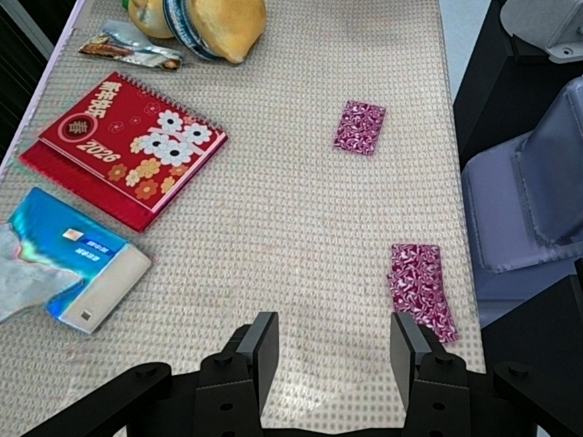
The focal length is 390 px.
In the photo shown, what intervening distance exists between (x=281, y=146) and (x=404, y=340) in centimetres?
43.9

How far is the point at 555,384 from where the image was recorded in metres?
0.087

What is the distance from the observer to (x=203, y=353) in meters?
0.418

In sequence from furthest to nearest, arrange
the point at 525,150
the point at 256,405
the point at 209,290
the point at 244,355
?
1. the point at 525,150
2. the point at 209,290
3. the point at 244,355
4. the point at 256,405

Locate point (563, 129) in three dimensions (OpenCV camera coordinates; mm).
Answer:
(392, -129, 518)

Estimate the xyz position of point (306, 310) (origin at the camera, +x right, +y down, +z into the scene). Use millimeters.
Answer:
(18, 101, 426)

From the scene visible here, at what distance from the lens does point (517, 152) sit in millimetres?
659

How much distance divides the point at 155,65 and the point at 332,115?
27.5 cm

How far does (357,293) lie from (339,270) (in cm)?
3.4

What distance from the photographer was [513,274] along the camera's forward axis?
0.621 metres

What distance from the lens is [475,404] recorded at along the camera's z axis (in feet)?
0.309

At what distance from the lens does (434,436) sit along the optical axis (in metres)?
0.067

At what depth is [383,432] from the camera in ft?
0.256

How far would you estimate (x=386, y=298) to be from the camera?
1.383 ft

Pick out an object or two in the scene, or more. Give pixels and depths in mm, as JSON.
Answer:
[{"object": "red spiral calendar notebook", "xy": [150, 164], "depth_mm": 524}, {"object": "snack packet", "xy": [133, 46], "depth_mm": 633}, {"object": "yellow plush toy", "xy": [199, 3], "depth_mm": 542}, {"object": "pink patterned square", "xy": [365, 116], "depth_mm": 540}]

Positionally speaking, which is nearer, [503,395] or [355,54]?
[503,395]

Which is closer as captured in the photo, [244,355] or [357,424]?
[244,355]

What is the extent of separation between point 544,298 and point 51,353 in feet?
1.889
